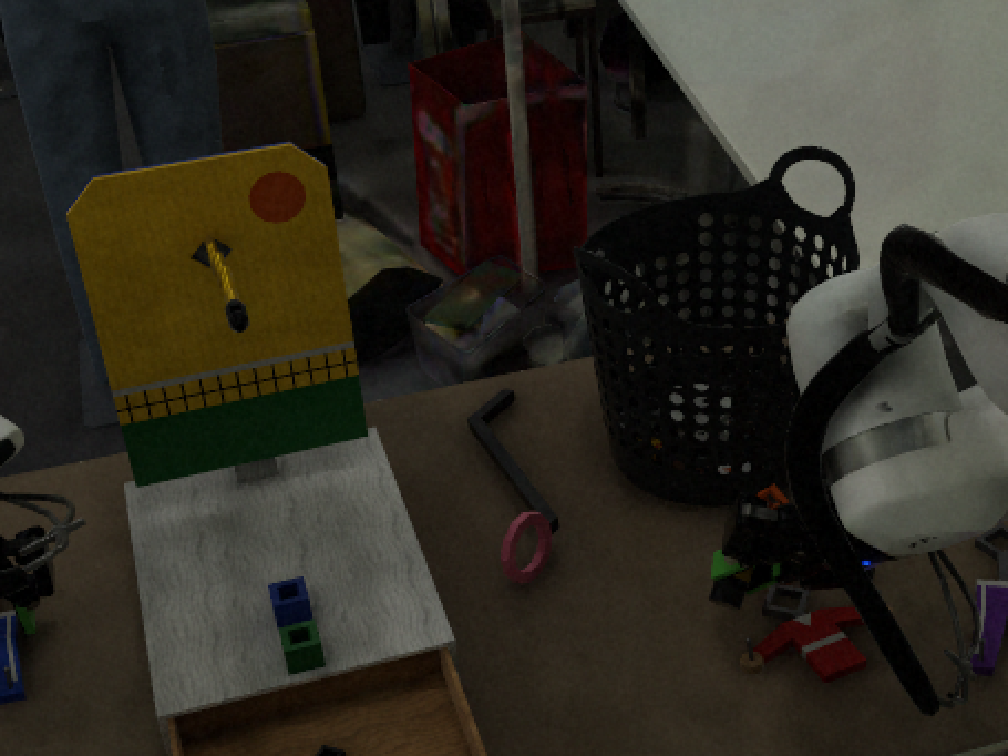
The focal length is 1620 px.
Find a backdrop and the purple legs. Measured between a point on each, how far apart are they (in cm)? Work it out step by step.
Backdrop: pixel (134, 231), depth ≈ 125.4 cm
Purple legs: pixel (995, 604), depth ≈ 131.6 cm
Gap in the image plane ≈ 74.4 cm
Depth gap = 131.6 - 125.4 = 6.2 cm
Total distance = √(gap in the image plane² + depth gap²) = √(74.4² + 6.2²) = 74.7 cm
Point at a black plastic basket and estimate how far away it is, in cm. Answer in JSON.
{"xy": [648, 233], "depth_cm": 152.2}
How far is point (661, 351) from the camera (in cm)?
135.1
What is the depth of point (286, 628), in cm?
122.7
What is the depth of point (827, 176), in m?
1.968
